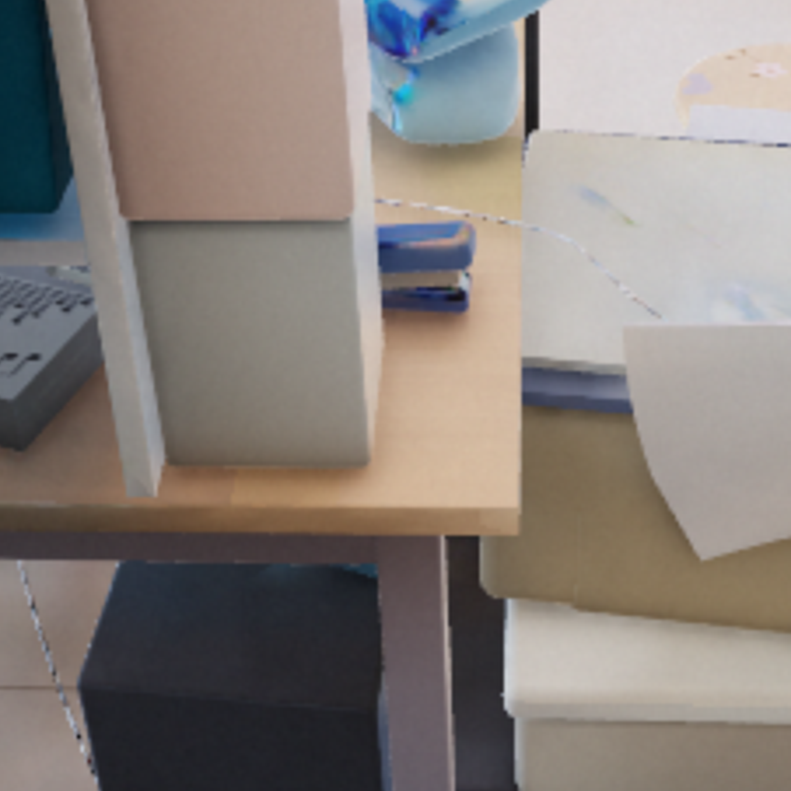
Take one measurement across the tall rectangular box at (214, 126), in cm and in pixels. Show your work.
True span ≈ 10.9 cm
Edge pixels: (105, 134), (367, 115)
Apparent span = √((367 − 105)² + (134 − 115)²) = 263 px
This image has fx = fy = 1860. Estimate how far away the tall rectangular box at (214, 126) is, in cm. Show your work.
Distance = focal length × true span / apparent span = 1860 × 10.9 / 263 = 77.1 cm
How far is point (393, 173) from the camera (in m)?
1.042
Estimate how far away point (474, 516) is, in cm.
81.2
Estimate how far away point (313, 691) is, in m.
1.110
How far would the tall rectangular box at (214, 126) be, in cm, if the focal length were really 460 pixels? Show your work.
Distance = focal length × true span / apparent span = 460 × 10.9 / 263 = 19.1 cm
